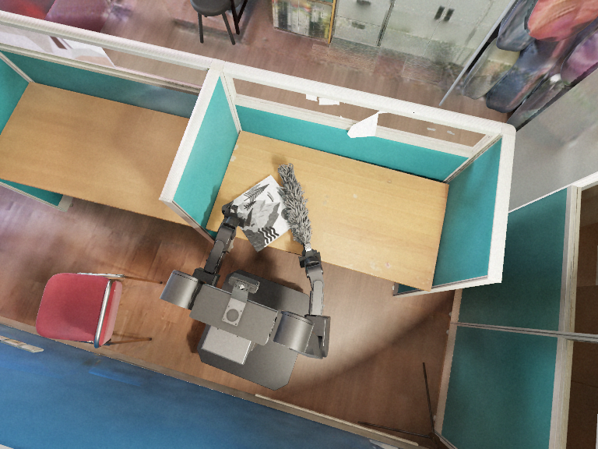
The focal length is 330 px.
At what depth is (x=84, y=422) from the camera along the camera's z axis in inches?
48.81

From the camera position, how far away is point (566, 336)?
133.2cm

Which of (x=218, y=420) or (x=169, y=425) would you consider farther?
(x=218, y=420)

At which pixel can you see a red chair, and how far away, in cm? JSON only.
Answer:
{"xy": [97, 297], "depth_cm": 188.8}

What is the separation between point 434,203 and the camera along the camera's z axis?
5.781ft

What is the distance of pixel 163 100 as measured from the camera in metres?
1.750

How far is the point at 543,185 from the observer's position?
1.984 meters

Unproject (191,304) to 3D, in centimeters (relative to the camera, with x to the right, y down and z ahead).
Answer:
(-35.3, 26.3, 107.5)

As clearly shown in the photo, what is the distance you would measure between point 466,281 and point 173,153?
62.63 inches

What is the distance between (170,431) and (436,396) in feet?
5.638

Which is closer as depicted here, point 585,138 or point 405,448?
point 585,138

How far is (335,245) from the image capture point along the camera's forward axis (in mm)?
1695

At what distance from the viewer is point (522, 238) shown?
176.6cm

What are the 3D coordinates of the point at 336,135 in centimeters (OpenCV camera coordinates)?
(19.2, -45.4, 166.1)

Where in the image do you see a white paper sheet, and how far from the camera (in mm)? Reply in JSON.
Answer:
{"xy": [361, 127], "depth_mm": 1522}

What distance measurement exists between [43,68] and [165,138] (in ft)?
2.351

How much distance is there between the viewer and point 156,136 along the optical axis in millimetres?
1831

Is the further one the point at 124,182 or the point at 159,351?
the point at 159,351

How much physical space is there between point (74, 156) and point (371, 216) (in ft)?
5.427
